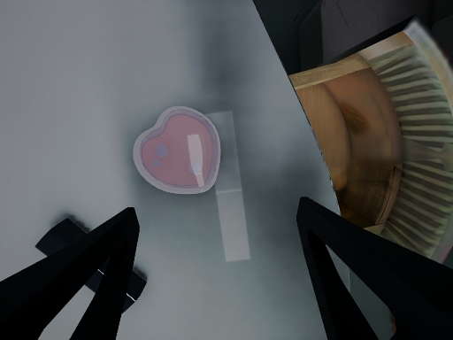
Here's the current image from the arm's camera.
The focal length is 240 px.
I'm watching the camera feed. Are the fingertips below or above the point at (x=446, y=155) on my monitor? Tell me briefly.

The fingertips appear below the point at (x=446, y=155) in the image.

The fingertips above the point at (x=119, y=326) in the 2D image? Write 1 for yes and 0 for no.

1.

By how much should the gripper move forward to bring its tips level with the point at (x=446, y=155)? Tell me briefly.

Approximately 121 mm.

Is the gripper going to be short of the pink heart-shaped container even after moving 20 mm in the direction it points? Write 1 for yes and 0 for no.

1

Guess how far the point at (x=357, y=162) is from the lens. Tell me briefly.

About 384 mm.

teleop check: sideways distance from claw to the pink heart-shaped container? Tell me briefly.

Maybe 29 mm to the left.

